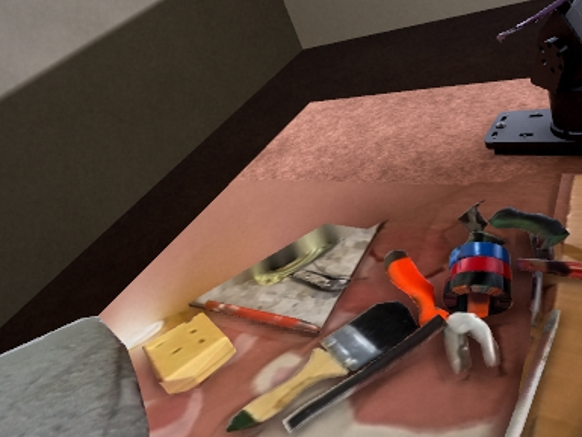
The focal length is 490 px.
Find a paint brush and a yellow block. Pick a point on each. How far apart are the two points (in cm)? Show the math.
Paint brush: pixel (349, 339), depth: about 43.3 cm
Yellow block: pixel (188, 353), depth: about 50.1 cm
Offset in the image plane: about 15.6 cm
Depth offset = 50.1 - 43.3 = 6.8 cm
Straight-line distance = sqrt(offset in the image plane^2 + depth offset^2) = sqrt(15.6^2 + 6.8^2) = 17.0 cm
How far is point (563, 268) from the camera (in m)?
0.40
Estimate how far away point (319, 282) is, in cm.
50.9
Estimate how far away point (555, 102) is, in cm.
51.3
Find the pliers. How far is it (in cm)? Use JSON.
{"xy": [452, 337], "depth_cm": 38.7}
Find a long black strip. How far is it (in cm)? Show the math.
Pixel: (318, 404)
Edges: (285, 429), (444, 320)
Span in the image = sqrt((444 - 285)^2 + (429 - 320)^2) = 193 px
Real span: about 15.5 cm
Depth = focal length * real span / span in the image = 490 * 15.5 / 193 = 39.4 cm
